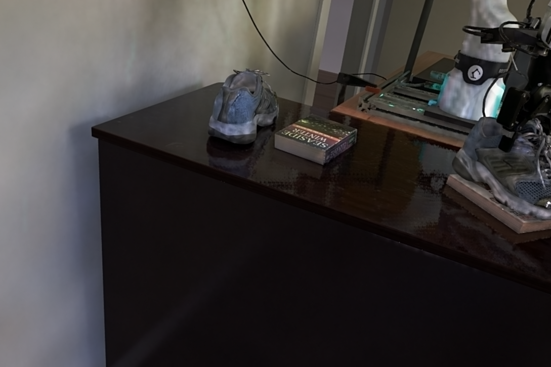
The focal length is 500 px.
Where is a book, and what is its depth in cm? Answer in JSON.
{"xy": [331, 136], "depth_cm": 98.2}
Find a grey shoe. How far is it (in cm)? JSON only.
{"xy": [519, 181], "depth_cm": 82.0}
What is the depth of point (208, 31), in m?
1.288
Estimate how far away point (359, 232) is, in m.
0.787
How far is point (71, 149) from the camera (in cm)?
96.6
